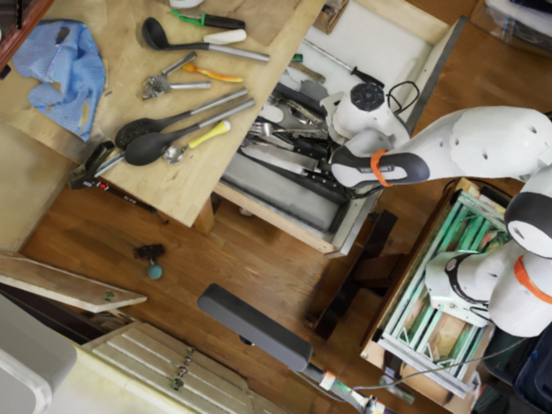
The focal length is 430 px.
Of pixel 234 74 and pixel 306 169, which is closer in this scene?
pixel 234 74

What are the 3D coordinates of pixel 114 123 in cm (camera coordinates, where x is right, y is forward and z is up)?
(-40.1, 104.3, 20.7)

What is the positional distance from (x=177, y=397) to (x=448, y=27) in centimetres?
130.3

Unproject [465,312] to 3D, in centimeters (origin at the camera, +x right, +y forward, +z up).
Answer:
(50.9, 117.7, -28.3)

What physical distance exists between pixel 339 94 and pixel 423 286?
0.57 meters

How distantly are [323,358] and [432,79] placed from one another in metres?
1.24

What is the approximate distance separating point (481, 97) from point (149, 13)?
68.83 inches

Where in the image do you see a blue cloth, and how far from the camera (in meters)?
(74, 70), 1.021 meters

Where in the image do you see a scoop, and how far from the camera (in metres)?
(170,153), 1.042 metres

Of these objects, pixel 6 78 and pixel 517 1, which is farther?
pixel 517 1

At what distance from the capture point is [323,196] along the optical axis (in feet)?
4.14

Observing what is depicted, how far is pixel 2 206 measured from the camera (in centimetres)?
152.0

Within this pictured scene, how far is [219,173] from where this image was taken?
105.2cm

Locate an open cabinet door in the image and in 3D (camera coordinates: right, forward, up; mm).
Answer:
[116,297], at (-536, 1412, -304)

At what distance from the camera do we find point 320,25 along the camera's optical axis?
133.8cm

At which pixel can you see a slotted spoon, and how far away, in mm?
(220, 100), 1060 mm

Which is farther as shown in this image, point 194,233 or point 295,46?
point 194,233

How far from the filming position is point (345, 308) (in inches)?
70.74

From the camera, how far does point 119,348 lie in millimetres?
1183

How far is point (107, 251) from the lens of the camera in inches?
72.53

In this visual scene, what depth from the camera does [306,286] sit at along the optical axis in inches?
75.87
